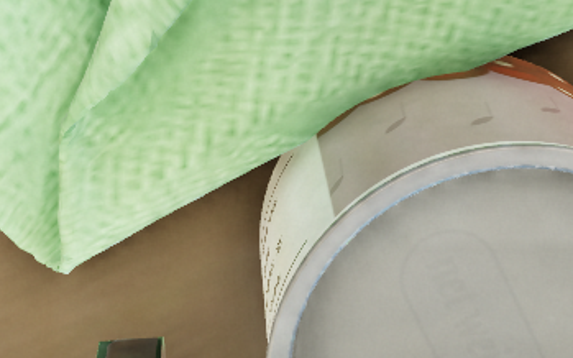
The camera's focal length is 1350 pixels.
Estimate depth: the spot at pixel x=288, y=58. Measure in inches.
The depth of the spot at pixel x=288, y=58 is 8.1 in.
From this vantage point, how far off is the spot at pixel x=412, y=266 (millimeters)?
From the viewpoint of this photo, the spot at pixel x=412, y=266 is 181 mm away.
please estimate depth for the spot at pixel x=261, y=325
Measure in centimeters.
In this image, the depth of the spot at pixel x=261, y=325 is roughly 23.6 cm.
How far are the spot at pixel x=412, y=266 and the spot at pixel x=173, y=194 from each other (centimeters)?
The direct distance between the spot at pixel x=412, y=266 and the spot at pixel x=173, y=194 works out to 4.9 cm.
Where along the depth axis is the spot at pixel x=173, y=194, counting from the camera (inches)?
The z-distance from the camera to the spot at pixel x=173, y=194 is 8.4 in.
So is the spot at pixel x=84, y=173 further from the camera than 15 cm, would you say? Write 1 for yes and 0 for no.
1
